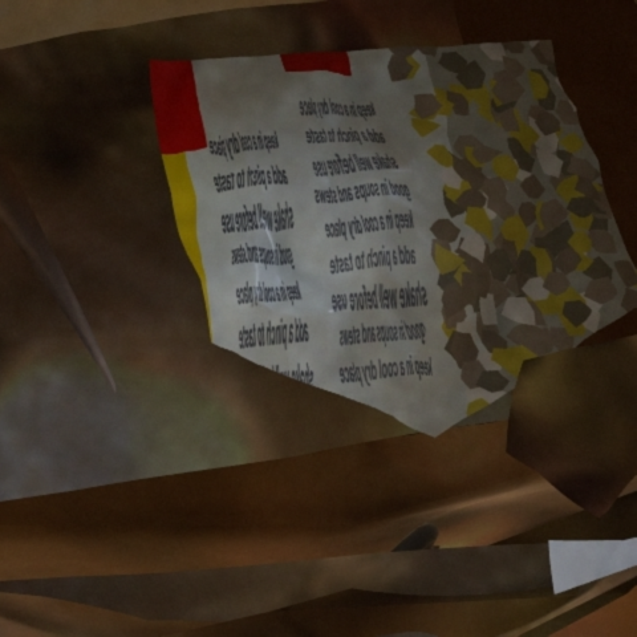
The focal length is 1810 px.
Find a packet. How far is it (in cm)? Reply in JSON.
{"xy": [301, 171], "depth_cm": 49.2}
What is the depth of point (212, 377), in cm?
55.7
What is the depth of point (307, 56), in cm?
51.4
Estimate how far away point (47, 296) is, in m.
0.562
